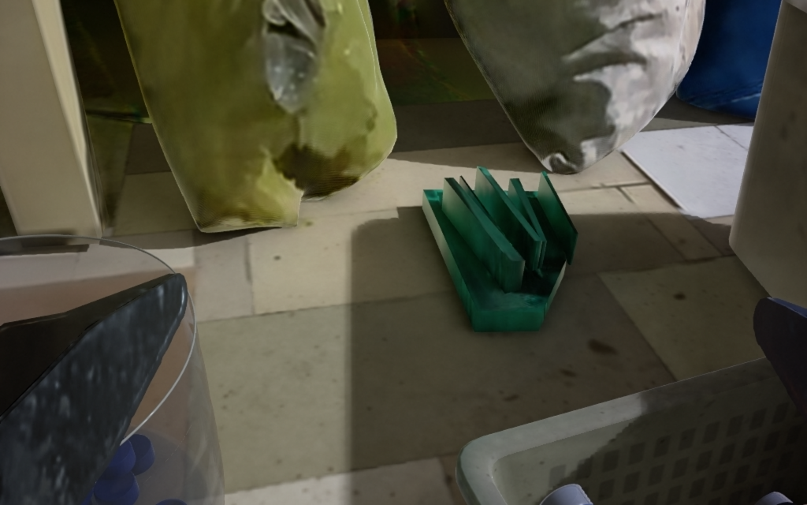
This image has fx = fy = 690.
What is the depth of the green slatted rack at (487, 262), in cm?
74.2
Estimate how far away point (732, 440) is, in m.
0.47
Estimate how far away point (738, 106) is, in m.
1.11
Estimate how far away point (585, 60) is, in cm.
86.5
